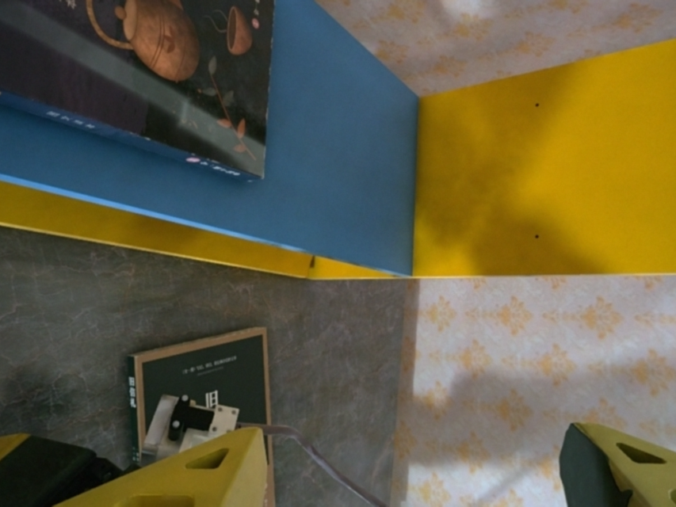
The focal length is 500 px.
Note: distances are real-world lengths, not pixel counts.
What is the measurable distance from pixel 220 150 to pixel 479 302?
23.93 inches

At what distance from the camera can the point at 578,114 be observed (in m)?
0.45

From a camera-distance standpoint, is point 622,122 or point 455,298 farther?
point 455,298

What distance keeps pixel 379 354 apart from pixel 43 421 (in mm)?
460

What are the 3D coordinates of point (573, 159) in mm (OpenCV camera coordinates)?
(213, -85, 445)

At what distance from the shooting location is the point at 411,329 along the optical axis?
2.843 feet

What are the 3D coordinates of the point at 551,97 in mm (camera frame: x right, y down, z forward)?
(201, -148, 465)

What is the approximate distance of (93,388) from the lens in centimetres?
39.4

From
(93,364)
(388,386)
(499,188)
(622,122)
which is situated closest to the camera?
(93,364)

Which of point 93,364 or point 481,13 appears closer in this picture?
point 93,364

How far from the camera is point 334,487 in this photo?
25.14 inches

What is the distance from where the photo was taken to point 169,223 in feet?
1.44

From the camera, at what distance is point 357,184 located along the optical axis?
44.1 cm

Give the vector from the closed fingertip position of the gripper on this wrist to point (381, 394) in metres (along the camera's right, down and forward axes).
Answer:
(0.050, 0.171, 0.643)

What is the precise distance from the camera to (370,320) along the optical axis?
722 millimetres

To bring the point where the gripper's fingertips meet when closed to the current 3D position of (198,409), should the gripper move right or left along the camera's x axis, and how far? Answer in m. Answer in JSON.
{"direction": "left", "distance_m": 0.103}

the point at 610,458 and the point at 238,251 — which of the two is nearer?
the point at 610,458

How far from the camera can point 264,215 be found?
345 mm

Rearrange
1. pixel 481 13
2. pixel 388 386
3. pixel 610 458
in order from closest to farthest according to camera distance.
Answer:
pixel 610 458, pixel 481 13, pixel 388 386

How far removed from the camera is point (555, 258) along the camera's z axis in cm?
44.1

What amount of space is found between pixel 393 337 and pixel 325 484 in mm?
240

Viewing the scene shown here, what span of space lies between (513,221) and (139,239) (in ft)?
1.09

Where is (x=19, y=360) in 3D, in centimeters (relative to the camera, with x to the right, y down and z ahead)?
(-21.7, 7.3, 35.4)

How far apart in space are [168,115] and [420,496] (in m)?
0.74

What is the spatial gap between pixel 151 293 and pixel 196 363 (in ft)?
0.24

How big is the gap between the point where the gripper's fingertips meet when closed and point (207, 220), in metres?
0.23

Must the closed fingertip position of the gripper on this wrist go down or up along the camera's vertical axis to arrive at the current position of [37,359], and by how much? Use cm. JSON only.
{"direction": "down", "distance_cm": 3.8}
